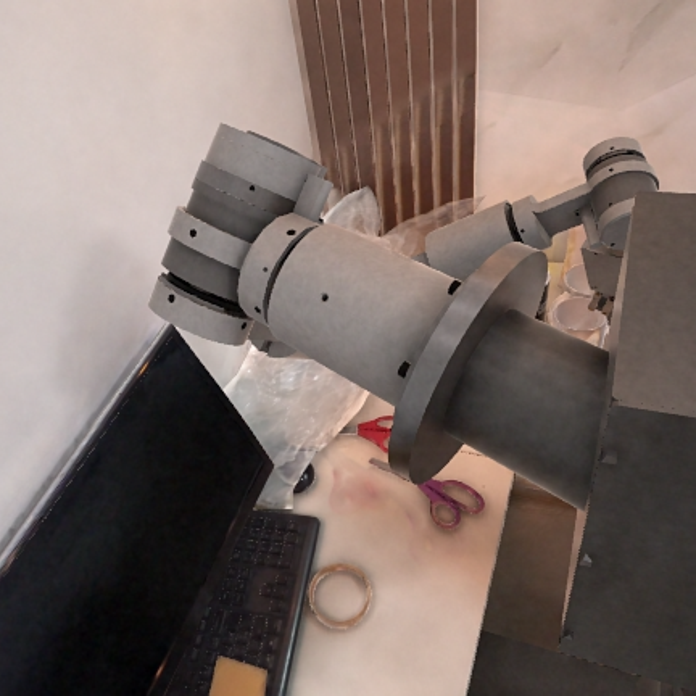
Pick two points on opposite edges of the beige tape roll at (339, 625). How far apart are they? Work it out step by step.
True size ≈ 9.0 cm
Opposite edges: (339, 562), (339, 627)
Apparent size = 627 − 562 = 65 px
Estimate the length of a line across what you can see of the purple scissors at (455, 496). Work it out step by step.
True size ≈ 7.1 cm
Opposite edges: (430, 509), (473, 488)
Apparent size = √((473 − 430)² + (509 − 488)²) = 48 px
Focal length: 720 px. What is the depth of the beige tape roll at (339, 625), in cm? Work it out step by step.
Distance = focal length × true size / apparent size = 720 × 9.0 / 65 = 99.7 cm
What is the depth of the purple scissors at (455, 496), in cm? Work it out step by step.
Distance = focal length × true size / apparent size = 720 × 7.1 / 48 = 106.5 cm
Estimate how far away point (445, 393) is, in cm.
41.5
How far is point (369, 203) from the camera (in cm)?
132.4
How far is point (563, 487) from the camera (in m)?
0.406
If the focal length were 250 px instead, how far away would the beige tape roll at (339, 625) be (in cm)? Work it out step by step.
Distance = focal length × true size / apparent size = 250 × 9.0 / 65 = 34.6 cm
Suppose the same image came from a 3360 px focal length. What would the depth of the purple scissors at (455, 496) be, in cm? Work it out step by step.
Distance = focal length × true size / apparent size = 3360 × 7.1 / 48 = 497.0 cm
